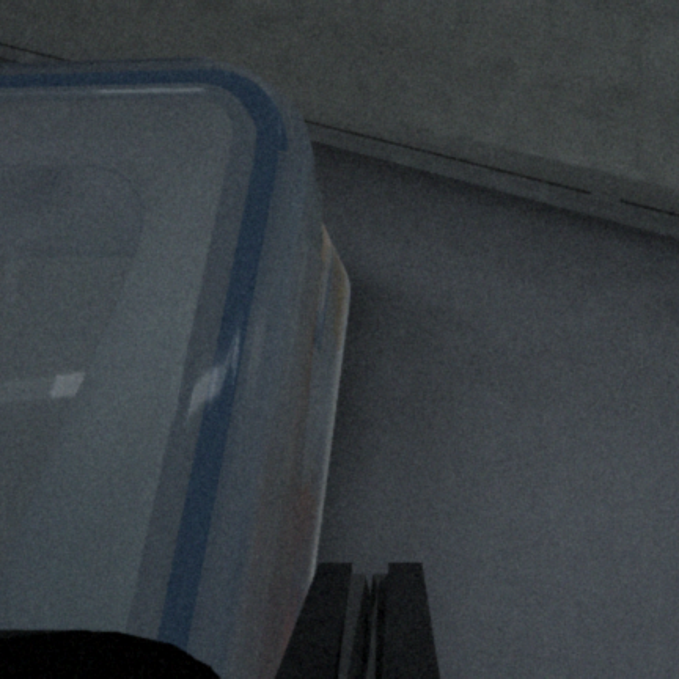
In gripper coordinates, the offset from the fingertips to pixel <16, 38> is 4.8 in to the left, 4.0 in up and 6.0 in forward.
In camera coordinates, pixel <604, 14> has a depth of 7.0 in.
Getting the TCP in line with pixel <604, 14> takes 2.2 in to the right and 4.0 in up.
